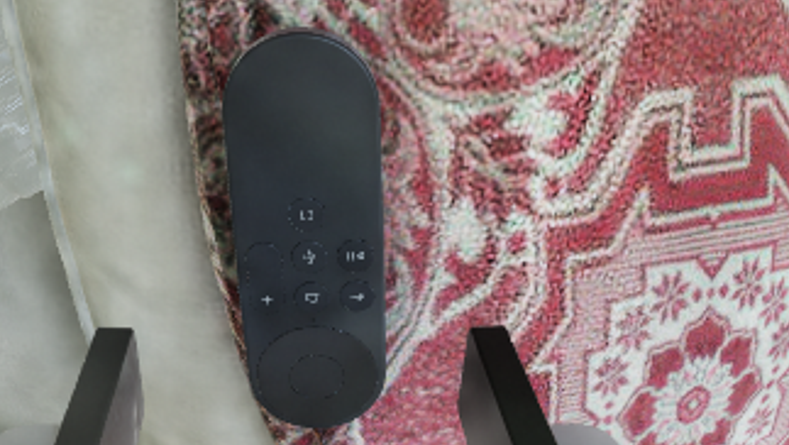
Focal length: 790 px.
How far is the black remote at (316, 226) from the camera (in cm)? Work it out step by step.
True span ≈ 3.8 cm
Opposite edges: (232, 230), (383, 224)
Apparent span = √((383 − 232)² + (230 − 224)²) = 151 px
Distance from the camera = focal length × true span ÷ apparent span = 790 × 3.8 ÷ 151 = 19.9 cm
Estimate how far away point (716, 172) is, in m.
0.200
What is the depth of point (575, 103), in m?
0.196
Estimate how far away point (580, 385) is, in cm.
22.1
